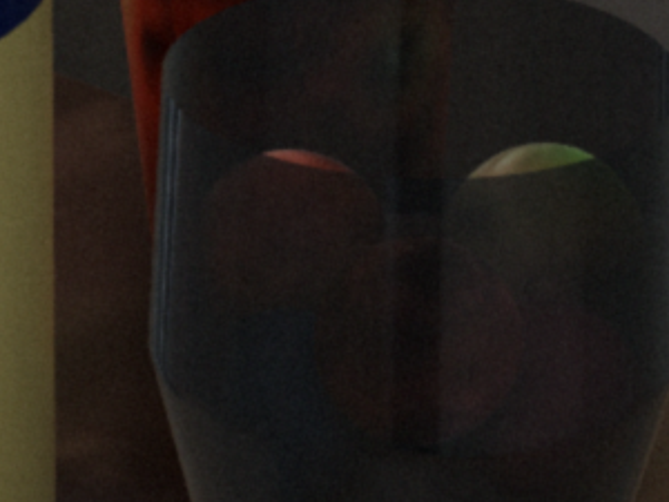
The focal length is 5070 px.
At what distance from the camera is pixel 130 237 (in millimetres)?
928

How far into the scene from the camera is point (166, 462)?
33.28 inches

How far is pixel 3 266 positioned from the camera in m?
0.755

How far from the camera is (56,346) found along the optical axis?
88.5cm

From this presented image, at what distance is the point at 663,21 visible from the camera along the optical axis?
89.8 centimetres

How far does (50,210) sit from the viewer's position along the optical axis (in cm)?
77.3

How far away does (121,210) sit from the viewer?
0.939 meters

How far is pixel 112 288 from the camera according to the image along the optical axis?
0.907m
